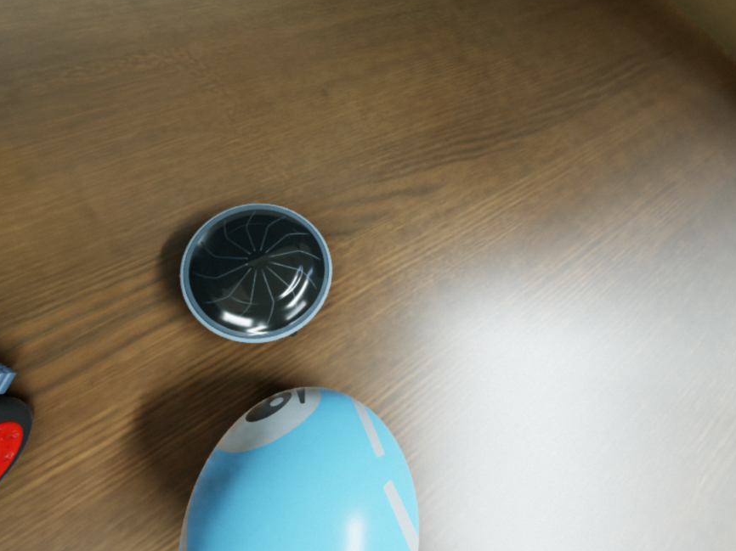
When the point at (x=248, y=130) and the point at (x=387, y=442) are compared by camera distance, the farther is the point at (x=248, y=130).
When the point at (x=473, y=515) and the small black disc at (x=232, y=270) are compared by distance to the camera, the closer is the small black disc at (x=232, y=270).
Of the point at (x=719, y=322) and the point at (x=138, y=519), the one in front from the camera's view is the point at (x=138, y=519).
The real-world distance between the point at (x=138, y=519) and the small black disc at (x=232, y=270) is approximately 8.8 cm.
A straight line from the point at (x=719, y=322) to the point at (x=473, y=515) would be 18.7 cm long.
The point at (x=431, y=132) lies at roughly 17.1 cm from the camera.
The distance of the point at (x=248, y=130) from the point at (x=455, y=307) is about 14.1 cm.
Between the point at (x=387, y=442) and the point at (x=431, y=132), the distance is 16.5 cm.
